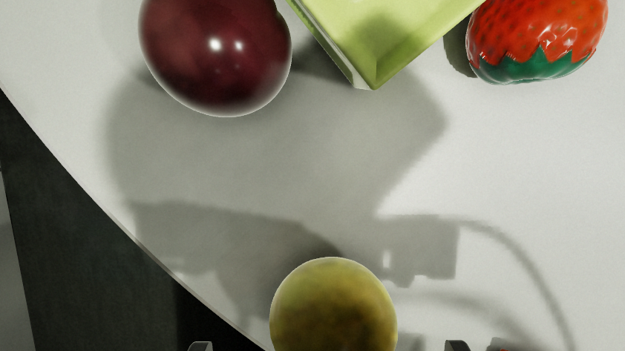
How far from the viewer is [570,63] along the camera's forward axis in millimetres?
105

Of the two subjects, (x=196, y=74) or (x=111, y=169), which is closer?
(x=196, y=74)

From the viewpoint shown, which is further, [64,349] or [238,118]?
[64,349]

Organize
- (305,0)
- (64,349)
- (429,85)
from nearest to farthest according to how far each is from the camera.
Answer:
1. (305,0)
2. (429,85)
3. (64,349)

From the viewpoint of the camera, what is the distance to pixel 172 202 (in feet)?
0.539

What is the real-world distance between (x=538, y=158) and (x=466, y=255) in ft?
0.194

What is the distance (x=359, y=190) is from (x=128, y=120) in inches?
4.51

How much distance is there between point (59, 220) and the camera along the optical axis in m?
0.980

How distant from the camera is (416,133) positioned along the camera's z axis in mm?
151

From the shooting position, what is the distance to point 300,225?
0.165 meters

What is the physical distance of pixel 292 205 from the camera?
0.532ft

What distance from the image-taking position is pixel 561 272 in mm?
167

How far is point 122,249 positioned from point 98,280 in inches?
5.27

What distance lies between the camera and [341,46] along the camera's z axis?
0.091m

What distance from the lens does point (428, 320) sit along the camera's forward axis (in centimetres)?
17.7

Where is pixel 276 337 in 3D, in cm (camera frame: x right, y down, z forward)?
(-1.4, 6.5, 13.4)

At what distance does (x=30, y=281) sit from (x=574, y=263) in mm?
1356

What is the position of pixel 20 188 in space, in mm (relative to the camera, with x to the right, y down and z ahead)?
(-836, 36, 959)

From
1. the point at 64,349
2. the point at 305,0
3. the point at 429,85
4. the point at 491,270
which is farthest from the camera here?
the point at 64,349

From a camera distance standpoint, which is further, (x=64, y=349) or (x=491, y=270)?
(x=64, y=349)

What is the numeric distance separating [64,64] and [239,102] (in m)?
0.098

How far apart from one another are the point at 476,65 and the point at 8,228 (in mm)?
1288

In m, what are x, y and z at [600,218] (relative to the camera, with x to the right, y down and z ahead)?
(0.145, 0.021, 0.158)
